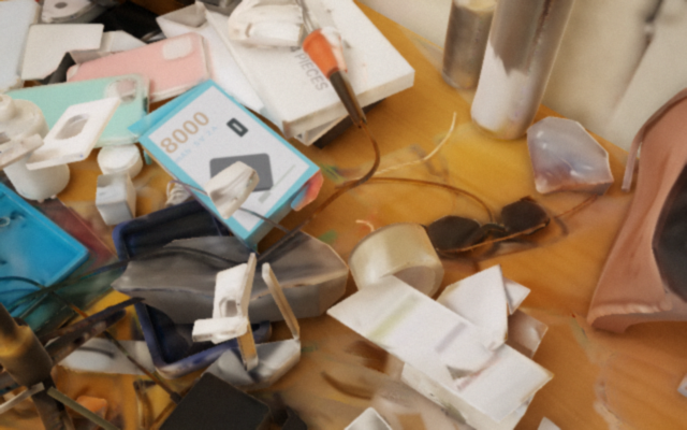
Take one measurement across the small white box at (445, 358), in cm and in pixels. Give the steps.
Real span ≈ 15.9 cm
Opposite edges: (348, 297), (526, 409)
Span in the image = √((526 - 348)² + (409 - 297)²) = 210 px
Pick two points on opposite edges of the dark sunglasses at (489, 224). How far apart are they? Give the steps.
Real span ≈ 12.2 cm
Opposite edges: (431, 239), (546, 211)
Span in the image = √((546 - 431)² + (239 - 211)²) = 118 px
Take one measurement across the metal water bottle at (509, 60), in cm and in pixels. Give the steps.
Real span ≈ 7.1 cm
Opposite edges: (485, 52), (550, 74)
Span in the image = √((550 - 485)² + (74 - 52)²) = 69 px
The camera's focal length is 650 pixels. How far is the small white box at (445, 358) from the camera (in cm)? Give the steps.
Distance from the camera = focal length · real span / span in the image = 650 · 15.9 / 210 = 49.2 cm
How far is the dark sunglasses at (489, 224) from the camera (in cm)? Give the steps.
Distance from the camera = focal length · real span / span in the image = 650 · 12.2 / 118 = 67.2 cm
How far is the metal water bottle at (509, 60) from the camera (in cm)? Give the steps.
Distance from the camera = focal length · real span / span in the image = 650 · 7.1 / 69 = 66.9 cm
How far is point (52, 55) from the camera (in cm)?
74.0
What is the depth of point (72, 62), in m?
0.79
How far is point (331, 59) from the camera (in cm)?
65.4
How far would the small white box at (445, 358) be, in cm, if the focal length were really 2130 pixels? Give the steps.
Distance from the camera = focal length · real span / span in the image = 2130 · 15.9 / 210 = 161.3 cm
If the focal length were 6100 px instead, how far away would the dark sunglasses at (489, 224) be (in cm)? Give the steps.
Distance from the camera = focal length · real span / span in the image = 6100 · 12.2 / 118 = 630.7 cm
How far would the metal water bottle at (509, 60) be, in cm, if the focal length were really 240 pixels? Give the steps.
Distance from the camera = focal length · real span / span in the image = 240 · 7.1 / 69 = 24.7 cm
